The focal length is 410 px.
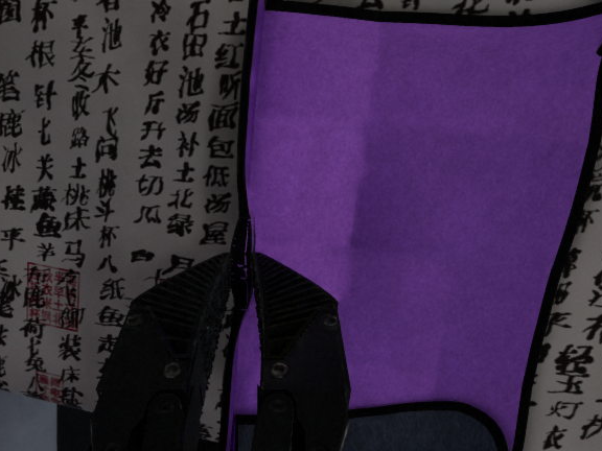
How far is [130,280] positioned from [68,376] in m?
0.110

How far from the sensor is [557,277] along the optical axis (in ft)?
0.916

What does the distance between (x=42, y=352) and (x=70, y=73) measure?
0.766 ft

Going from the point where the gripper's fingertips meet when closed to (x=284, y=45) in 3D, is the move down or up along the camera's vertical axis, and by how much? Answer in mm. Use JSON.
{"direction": "up", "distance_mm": 129}

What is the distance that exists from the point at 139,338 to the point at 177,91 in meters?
0.215

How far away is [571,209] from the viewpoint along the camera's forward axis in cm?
26.8

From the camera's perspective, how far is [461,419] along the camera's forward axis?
0.300 meters

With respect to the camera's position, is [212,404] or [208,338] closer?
[208,338]

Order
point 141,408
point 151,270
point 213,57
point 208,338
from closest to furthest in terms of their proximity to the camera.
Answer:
point 141,408, point 208,338, point 213,57, point 151,270

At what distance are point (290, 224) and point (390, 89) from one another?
0.353 feet

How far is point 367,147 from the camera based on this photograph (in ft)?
0.887

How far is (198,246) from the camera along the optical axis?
1.005 ft

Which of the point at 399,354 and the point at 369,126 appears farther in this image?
the point at 399,354

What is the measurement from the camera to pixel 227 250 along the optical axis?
30.4cm

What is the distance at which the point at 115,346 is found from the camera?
11.8 centimetres

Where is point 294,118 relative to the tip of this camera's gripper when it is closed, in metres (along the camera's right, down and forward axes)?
(0.021, -0.085, 0.079)

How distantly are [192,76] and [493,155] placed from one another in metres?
0.207

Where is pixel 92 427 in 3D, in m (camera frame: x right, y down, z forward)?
(-0.051, 0.049, 0.096)

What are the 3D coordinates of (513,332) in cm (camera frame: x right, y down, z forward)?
(14.5, 7.3, 29.0)

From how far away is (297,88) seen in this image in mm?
258

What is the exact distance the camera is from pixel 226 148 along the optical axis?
0.291 meters

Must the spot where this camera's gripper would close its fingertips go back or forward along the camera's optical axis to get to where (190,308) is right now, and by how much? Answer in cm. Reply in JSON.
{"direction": "back", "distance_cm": 4.4}

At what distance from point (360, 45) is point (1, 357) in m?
0.389

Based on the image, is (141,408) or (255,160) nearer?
(141,408)

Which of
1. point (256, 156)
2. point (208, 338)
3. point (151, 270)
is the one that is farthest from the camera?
point (151, 270)

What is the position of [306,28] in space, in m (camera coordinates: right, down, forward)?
(0.003, -0.123, 0.255)

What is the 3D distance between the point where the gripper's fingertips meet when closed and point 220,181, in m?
0.131
